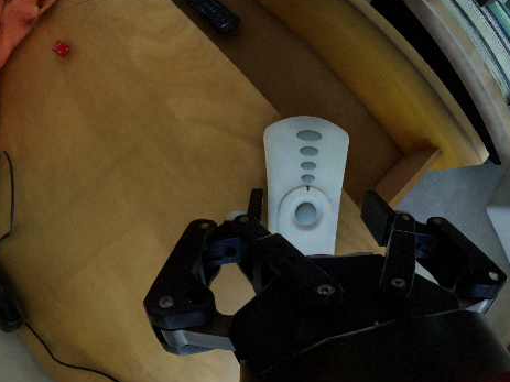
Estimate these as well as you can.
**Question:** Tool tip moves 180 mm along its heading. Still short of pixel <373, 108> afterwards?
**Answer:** yes

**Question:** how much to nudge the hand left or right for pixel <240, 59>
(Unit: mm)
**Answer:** 82 left

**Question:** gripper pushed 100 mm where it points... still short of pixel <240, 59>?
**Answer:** yes

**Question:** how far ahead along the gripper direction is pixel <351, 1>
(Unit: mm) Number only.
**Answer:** 156

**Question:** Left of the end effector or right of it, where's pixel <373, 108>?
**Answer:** right

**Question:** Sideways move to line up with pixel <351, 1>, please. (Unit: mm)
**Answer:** 74 right

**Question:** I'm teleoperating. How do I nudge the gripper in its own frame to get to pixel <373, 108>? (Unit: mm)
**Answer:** 151 right / 43 up / 260 forward

